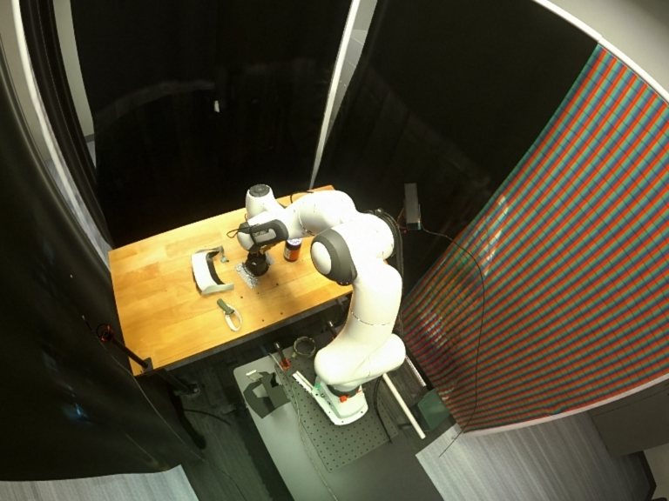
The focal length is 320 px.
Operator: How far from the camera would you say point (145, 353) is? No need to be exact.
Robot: 1.00 m
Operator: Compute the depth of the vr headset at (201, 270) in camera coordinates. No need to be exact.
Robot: 1.17 m
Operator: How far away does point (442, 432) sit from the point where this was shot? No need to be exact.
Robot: 1.85 m
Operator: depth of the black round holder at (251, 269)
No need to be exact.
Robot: 1.28 m
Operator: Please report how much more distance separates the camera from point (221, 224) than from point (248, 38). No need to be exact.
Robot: 0.36 m
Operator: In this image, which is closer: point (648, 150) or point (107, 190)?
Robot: point (648, 150)
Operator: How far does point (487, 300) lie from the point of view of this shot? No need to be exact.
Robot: 1.31 m
